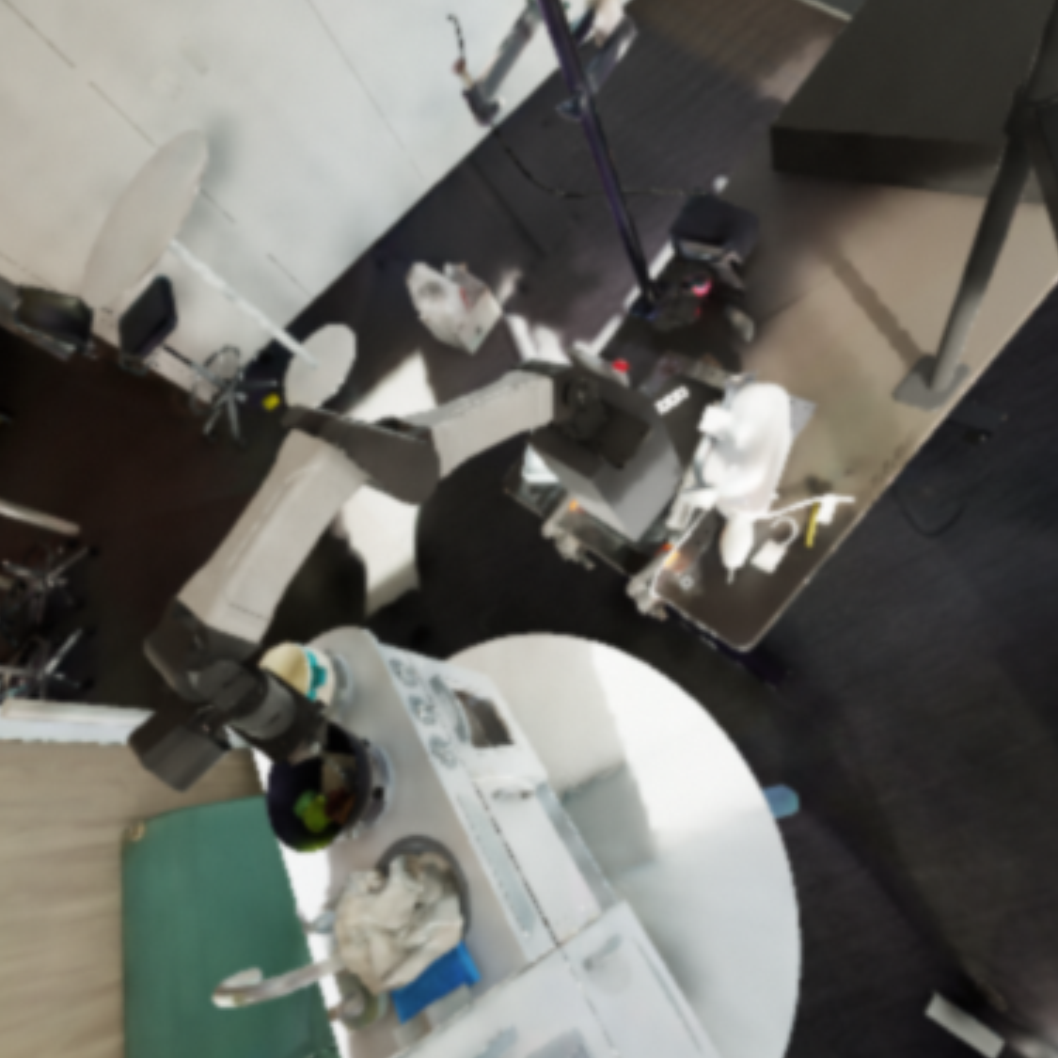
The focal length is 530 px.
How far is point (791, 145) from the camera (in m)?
0.97
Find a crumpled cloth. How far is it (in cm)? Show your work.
Location: (427, 892)
Opposite edges: (338, 945), (459, 898)
Apparent span = √((459 − 338)² + (945 − 898)²) = 130 px
Actual span ≈ 15.8 cm
Distance = focal length × actual span / apparent span = 530 × 15.8 / 130 = 64.4 cm
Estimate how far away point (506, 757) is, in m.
0.95
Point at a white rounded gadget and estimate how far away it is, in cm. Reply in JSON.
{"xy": [749, 424], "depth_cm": 78.3}
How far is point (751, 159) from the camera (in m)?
1.07
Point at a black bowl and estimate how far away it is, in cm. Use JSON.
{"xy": [303, 777], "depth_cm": 78.3}
